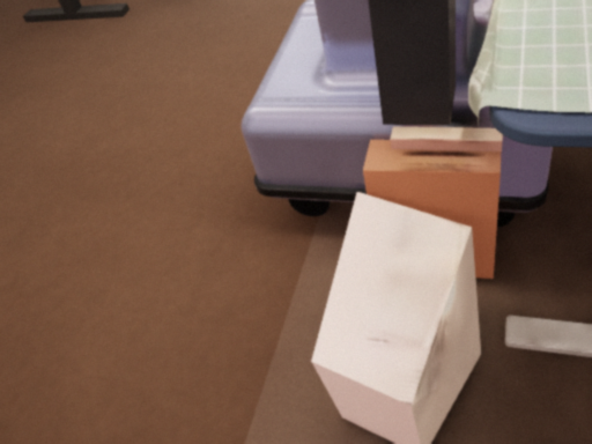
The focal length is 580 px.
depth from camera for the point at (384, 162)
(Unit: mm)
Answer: The camera is 1239 millimetres from the point at (384, 162).
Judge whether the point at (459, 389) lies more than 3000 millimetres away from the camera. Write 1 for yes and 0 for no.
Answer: 0
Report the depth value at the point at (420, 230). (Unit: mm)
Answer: Somewhere near 1146 millimetres.
